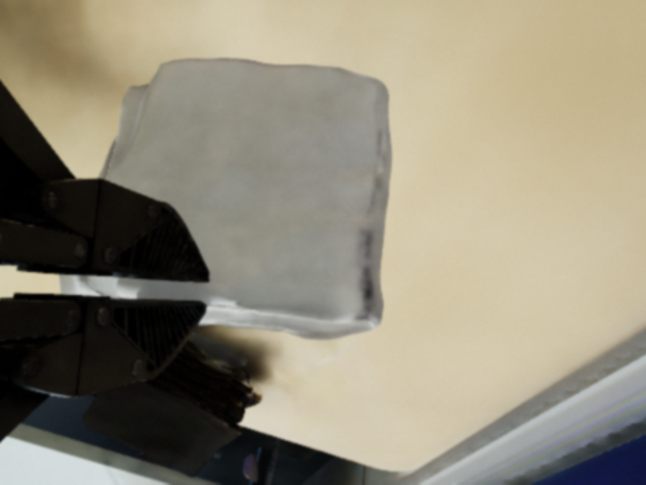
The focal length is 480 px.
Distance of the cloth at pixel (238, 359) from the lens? The cloth at pixel (238, 359) sits about 0.680 m away.
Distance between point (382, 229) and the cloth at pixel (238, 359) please I'd say 0.507 m.
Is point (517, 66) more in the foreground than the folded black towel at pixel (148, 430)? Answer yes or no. yes
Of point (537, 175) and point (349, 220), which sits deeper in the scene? Point (537, 175), by depth.
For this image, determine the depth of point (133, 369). That's 0.146 m.
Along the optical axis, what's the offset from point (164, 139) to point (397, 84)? 0.106 m farther.
